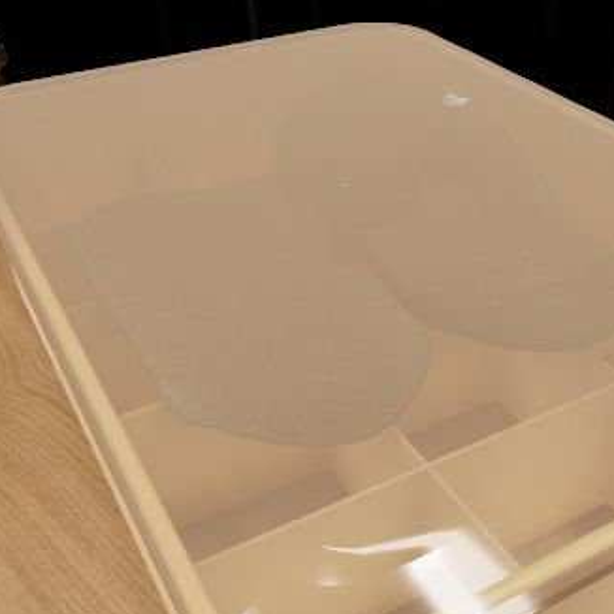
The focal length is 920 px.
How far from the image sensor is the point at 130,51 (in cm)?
147.7

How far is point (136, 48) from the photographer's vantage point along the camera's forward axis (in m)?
1.471

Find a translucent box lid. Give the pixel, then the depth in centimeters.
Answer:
[388,456], 17.5 centimeters

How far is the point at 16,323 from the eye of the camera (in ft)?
1.228

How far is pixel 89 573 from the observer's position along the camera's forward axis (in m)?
0.266

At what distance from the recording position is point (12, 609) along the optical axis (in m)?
0.258

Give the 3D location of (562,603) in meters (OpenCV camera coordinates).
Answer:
(0.047, 0.055, 0.168)

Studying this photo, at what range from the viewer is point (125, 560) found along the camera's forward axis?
0.269 m

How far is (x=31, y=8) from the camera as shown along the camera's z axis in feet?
4.411

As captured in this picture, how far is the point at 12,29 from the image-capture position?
1.344 meters

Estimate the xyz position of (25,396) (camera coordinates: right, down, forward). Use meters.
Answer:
(-0.097, 0.031, 0.335)
